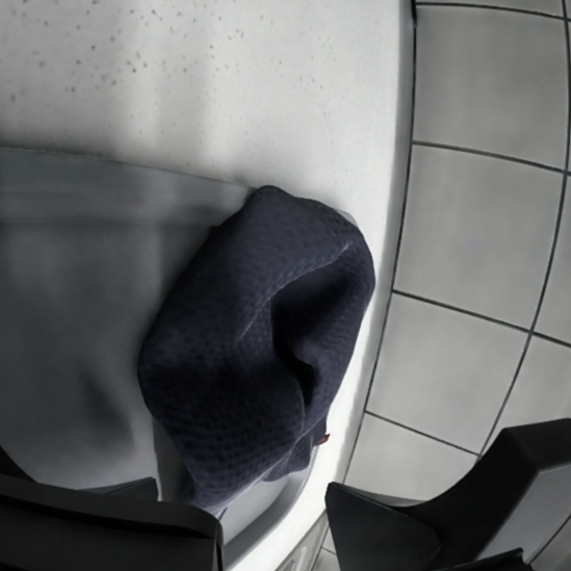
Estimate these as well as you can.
closer: the dark towel @ (x=273, y=286) or the spot at pixel (x=423, y=72) ... dark towel @ (x=273, y=286)
more distant of the spot at pixel (x=348, y=34) / the spot at pixel (x=209, y=187) ... spot at pixel (x=348, y=34)
depth gap the spot at pixel (x=348, y=87) vs the spot at pixel (x=251, y=57) (millimeters) ... 99
